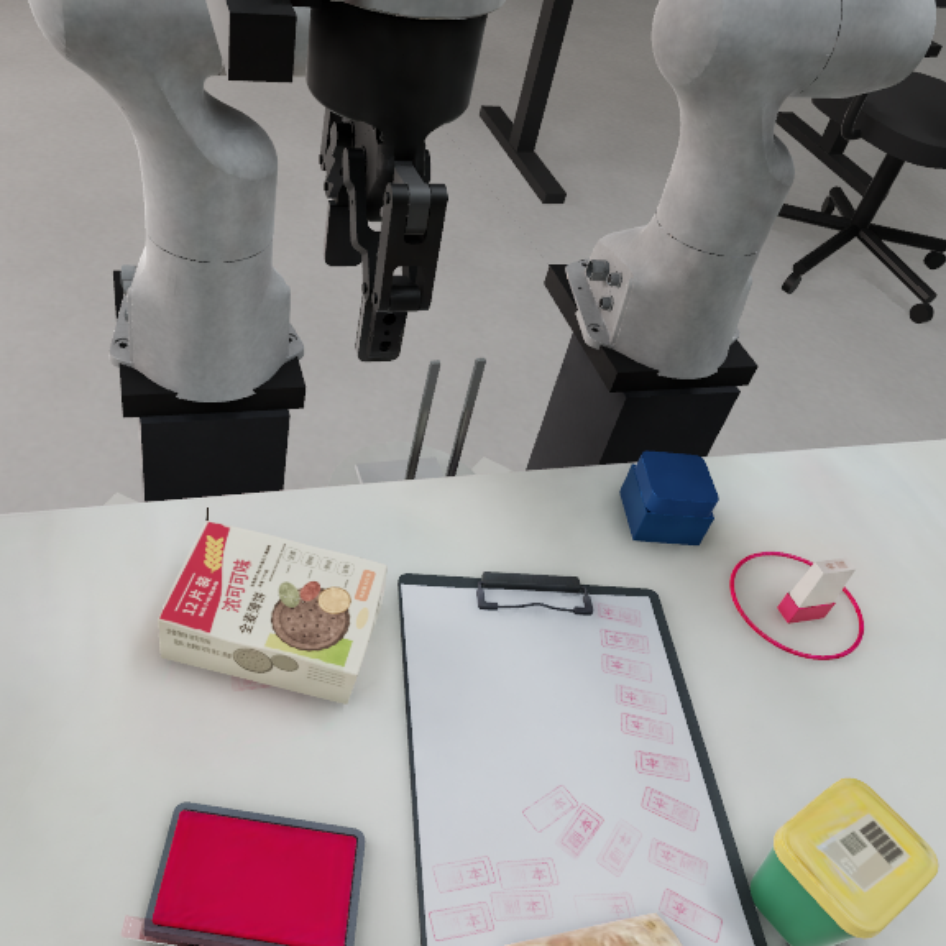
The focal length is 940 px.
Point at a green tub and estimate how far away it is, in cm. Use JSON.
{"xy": [810, 927], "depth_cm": 57.6}
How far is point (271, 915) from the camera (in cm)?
56.5
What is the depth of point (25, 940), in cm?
54.6
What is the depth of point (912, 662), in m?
0.785
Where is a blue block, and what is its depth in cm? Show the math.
Position in the image: (649, 503)
Endpoints: (665, 543), (672, 453)
Size in pixels = sqrt((672 - 665)^2 + (543 - 453)^2) = 90 px
Real size ≈ 8.1 cm
Distance = focal length * real size / size in pixels = 940 * 8.1 / 90 = 84.6 cm
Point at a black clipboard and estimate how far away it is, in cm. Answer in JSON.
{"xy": [713, 792], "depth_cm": 67.0}
